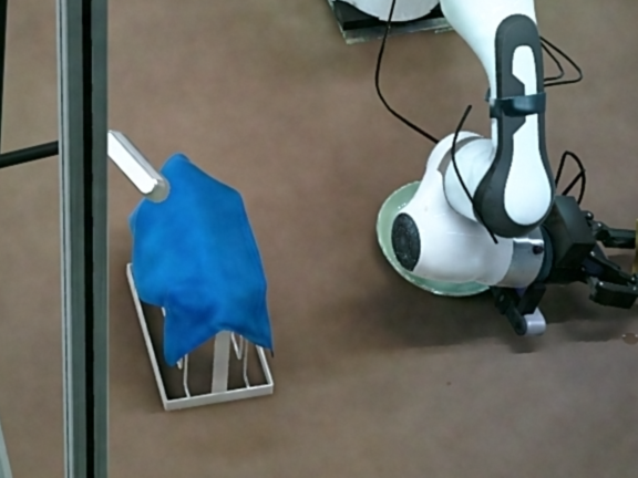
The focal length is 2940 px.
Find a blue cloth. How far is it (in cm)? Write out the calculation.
Location: (215, 301)
Edge pixels: (131, 264), (258, 251)
Span in pixels = sqrt((258 - 131)**2 + (264 - 251)**2) = 128 px
Real span ~ 15.8 cm
Distance = focal length * real span / span in pixels = 2940 * 15.8 / 128 = 362.9 cm
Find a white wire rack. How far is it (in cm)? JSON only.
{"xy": [265, 390], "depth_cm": 356.8}
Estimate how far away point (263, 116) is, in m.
3.895
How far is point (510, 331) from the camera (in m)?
3.658
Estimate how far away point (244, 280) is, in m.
3.478
